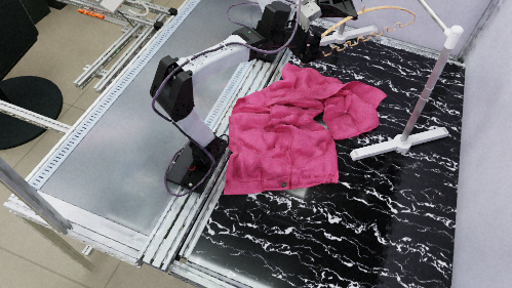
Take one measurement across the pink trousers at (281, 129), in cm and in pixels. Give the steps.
Physical size: about 44.6 cm
Opposite edges: (228, 126), (356, 135)
Size in pixels = sqrt((356 - 228)^2 + (135 - 126)^2) = 128 px
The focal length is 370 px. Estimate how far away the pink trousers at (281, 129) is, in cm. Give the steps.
Distance from the camera = focal length * physical size / size in pixels = 370 * 44.6 / 128 = 128.9 cm
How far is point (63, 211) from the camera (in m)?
1.095
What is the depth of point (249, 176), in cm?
117.6
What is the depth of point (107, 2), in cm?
165.4
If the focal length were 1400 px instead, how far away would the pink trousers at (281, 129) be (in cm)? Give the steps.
Distance from the camera = focal length * physical size / size in pixels = 1400 * 44.6 / 128 = 487.8 cm
